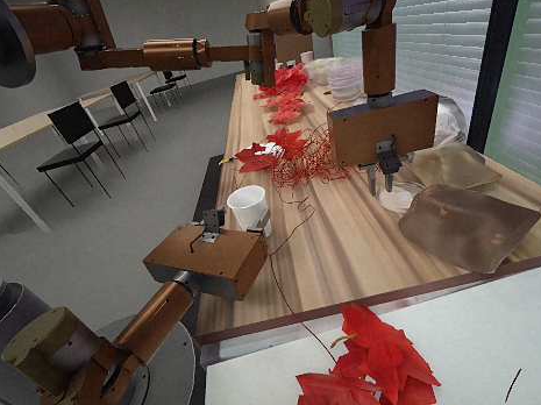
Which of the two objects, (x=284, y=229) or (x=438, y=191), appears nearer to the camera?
(x=438, y=191)

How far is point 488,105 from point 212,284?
641 millimetres

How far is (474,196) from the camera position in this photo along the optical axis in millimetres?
365

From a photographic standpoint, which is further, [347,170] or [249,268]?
[347,170]

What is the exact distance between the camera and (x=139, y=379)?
2.504ft

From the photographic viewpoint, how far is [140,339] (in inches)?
10.88

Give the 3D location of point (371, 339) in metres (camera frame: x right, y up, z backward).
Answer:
(0.114, -0.151, -0.292)

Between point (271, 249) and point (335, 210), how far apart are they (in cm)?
15.2

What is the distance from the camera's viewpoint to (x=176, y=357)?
79.9 centimetres

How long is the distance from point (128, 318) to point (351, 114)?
1013 millimetres

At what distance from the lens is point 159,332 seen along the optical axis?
0.954 ft

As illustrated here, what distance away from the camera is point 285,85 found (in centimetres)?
131.3

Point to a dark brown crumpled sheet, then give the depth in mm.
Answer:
(490,237), 328 mm

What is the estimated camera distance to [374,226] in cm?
45.8

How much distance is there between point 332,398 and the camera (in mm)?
252

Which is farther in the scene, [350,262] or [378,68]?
[350,262]

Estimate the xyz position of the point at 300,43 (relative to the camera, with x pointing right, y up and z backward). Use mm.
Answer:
(218, 1114, -1820)

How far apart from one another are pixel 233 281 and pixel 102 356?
136mm
